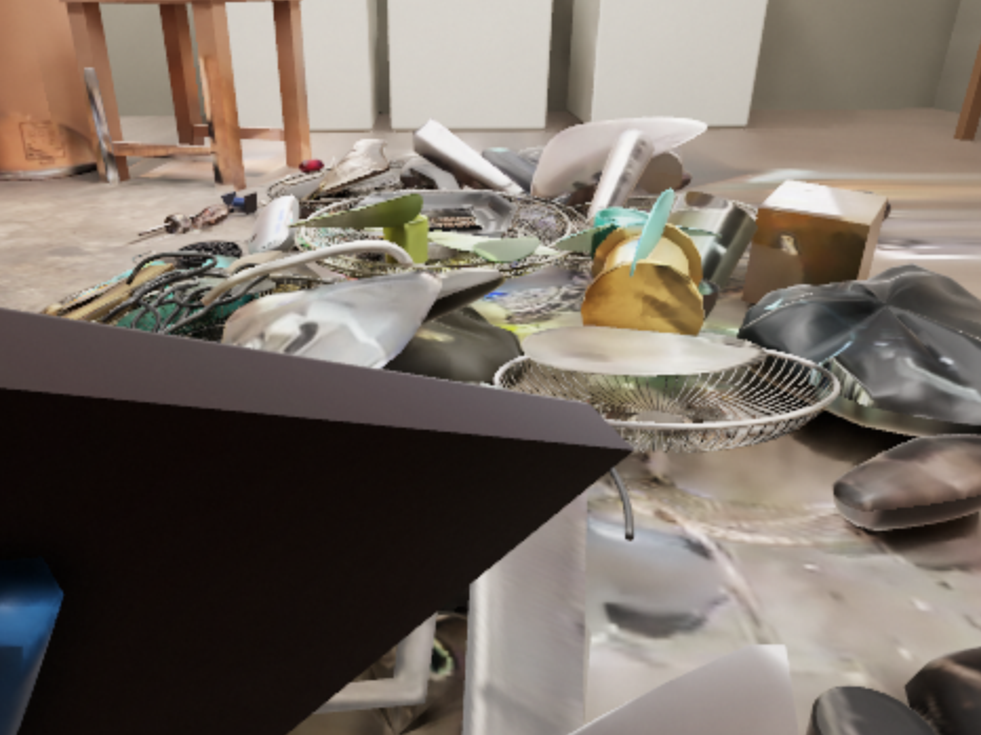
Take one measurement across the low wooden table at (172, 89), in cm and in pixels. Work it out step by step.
True size ≈ 56.1 cm
Edges: (84, 93), (307, 84)
Apparent size = √((307 - 84)² + (93 - 84)²) = 223 px
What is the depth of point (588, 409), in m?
0.120
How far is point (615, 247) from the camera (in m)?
0.716
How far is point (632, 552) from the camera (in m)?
0.573
